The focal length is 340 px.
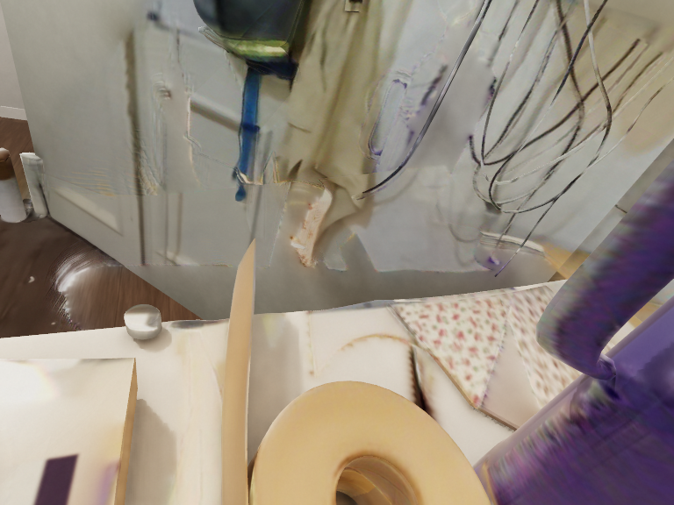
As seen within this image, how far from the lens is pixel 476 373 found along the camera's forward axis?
12.28 inches

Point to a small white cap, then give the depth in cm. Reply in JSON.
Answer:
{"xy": [136, 319], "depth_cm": 24.4}

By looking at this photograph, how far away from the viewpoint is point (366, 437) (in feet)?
0.599

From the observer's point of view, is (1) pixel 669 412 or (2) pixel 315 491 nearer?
(1) pixel 669 412

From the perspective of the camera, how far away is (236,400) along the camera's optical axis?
19.8 cm

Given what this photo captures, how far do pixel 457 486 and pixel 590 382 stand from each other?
0.273 ft

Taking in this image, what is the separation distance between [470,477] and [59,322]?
5.094 feet

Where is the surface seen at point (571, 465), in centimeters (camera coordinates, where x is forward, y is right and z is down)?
(14.6, 10.0, 9.1)

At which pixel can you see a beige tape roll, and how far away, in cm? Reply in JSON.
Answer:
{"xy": [396, 460], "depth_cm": 17.7}

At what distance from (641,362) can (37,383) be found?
0.880 feet

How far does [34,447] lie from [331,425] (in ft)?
0.434

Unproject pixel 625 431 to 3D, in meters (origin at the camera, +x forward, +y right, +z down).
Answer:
(0.129, 0.109, 0.068)

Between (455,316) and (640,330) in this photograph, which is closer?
(640,330)

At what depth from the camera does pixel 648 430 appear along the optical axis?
12.2cm

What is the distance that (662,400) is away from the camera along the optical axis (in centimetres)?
12.0

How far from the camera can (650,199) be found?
0.107 meters

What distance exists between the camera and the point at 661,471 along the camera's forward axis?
0.389 ft

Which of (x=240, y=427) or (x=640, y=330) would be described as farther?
(x=240, y=427)

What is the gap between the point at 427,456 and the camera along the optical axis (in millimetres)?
183
